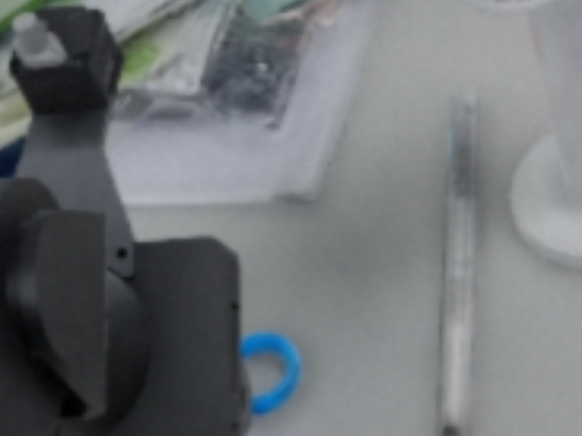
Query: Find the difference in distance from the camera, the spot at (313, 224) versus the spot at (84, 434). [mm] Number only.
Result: 205
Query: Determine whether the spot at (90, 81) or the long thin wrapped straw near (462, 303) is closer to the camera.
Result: spot at (90, 81)
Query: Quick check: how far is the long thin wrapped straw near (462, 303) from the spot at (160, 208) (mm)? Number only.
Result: 142
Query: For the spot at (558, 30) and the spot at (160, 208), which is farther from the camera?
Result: spot at (160, 208)
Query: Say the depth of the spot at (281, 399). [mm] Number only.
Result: 804
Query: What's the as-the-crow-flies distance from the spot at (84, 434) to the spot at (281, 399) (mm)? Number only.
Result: 153
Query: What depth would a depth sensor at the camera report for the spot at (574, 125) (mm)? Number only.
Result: 795
